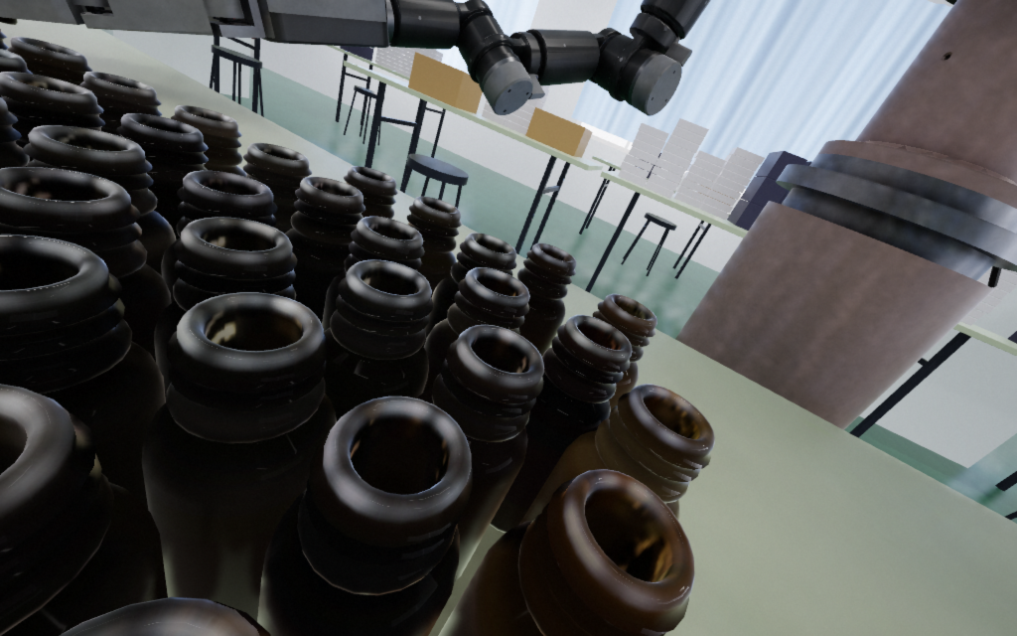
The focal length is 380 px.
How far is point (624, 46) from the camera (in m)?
0.559
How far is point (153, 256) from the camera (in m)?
0.083
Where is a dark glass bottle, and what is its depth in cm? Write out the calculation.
Location: (385, 465)
Edges: (290, 507), (459, 537)
Span in pixels = √((459 - 290)² + (537 - 507)²) = 172 px
Real span ≈ 2.1 cm
Depth = focal length · real span / span in pixels = 380 · 2.1 / 172 = 4.6 cm
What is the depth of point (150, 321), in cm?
6.8
